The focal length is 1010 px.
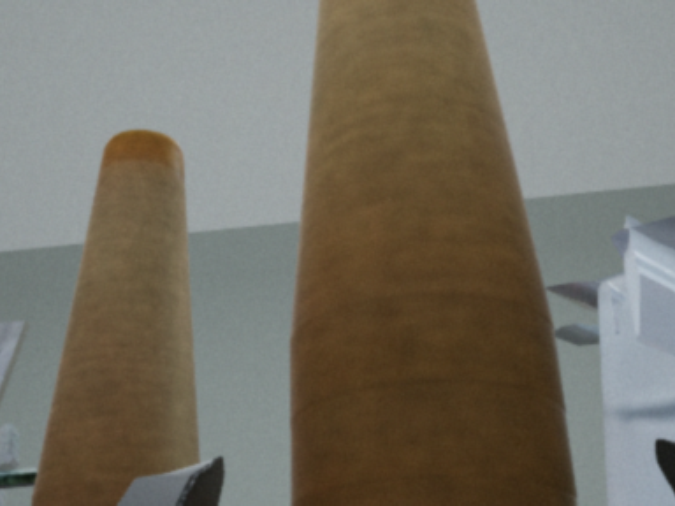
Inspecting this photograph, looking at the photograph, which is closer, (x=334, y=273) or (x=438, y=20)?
(x=334, y=273)

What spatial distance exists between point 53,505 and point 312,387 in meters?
0.192

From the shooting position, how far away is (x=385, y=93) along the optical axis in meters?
0.264

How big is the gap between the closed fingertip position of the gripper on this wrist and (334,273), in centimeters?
4.8

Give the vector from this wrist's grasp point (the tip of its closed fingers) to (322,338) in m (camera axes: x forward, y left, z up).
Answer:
(0.005, 0.026, 0.025)

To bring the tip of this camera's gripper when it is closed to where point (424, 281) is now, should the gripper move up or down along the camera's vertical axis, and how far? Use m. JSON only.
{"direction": "up", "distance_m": 0.039}

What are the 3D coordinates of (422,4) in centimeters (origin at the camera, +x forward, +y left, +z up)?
(27.9, -2.4, 6.9)

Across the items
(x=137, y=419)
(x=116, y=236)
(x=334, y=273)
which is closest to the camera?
(x=334, y=273)

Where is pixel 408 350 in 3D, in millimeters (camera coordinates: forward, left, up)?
(227, -16, -22)

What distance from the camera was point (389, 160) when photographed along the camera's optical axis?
0.252 metres

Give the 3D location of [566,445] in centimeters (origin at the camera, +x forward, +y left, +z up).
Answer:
(23.7, -5.4, -4.5)

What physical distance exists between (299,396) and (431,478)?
4.3cm

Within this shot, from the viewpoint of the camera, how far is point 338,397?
23.0cm

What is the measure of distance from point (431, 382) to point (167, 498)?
6.8 cm

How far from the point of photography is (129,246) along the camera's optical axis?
438 millimetres

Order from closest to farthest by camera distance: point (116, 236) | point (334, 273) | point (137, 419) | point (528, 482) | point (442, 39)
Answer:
point (528, 482) → point (334, 273) → point (442, 39) → point (137, 419) → point (116, 236)

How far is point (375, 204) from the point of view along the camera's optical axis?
247mm

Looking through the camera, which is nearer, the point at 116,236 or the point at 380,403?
the point at 380,403

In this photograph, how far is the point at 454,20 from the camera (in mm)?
281

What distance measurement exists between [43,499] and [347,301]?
0.210 metres

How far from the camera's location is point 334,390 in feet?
0.757

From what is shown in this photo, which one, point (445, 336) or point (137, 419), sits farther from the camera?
point (137, 419)

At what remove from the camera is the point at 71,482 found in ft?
1.267

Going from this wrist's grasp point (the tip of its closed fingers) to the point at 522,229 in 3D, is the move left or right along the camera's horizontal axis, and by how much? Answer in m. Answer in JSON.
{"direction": "right", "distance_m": 0.024}

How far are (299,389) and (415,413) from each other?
35 millimetres

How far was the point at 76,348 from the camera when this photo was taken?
419 millimetres

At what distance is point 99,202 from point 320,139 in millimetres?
212
